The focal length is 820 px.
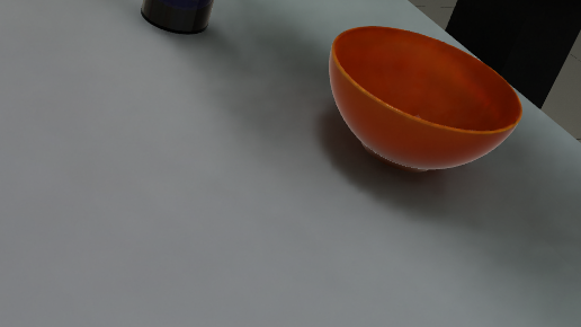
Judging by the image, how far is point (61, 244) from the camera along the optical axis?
35.2 cm

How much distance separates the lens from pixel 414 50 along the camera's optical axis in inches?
20.29

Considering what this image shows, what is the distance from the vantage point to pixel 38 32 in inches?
19.30

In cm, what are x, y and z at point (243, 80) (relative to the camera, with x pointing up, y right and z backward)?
(5.2, -2.9, -51.1)

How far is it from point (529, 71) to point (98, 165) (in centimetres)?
72.5

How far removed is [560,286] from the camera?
16.69 inches

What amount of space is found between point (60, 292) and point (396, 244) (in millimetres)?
168

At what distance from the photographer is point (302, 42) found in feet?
1.90

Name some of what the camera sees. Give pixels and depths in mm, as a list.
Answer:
- orange bowl (441, 87): 515 mm

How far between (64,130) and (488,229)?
230 millimetres

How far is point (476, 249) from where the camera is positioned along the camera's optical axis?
0.43 metres

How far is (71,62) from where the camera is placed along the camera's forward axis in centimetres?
47.2

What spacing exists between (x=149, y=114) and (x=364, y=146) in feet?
0.41

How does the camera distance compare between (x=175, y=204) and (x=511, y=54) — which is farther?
(x=511, y=54)

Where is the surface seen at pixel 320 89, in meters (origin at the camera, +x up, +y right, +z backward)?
(0.048, 0.019, -0.529)

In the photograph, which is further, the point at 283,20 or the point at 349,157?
the point at 283,20

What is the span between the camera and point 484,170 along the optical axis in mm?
501

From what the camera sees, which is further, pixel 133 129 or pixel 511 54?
pixel 511 54
